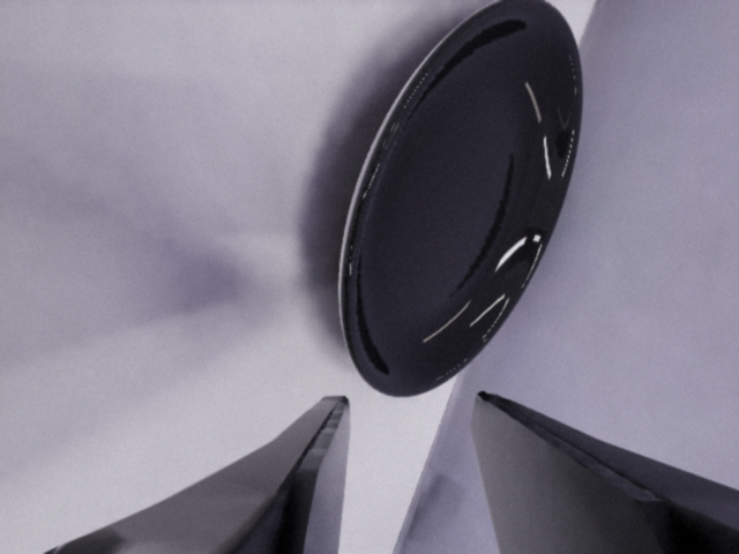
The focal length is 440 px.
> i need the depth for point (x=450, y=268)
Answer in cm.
19.8 cm
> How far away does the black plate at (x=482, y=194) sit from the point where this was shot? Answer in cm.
19.3 cm
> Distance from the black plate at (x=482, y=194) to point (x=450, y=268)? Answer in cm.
3.5 cm
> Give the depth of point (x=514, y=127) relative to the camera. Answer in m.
0.190 m
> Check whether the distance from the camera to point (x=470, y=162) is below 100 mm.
No
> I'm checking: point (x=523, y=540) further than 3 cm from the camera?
Yes
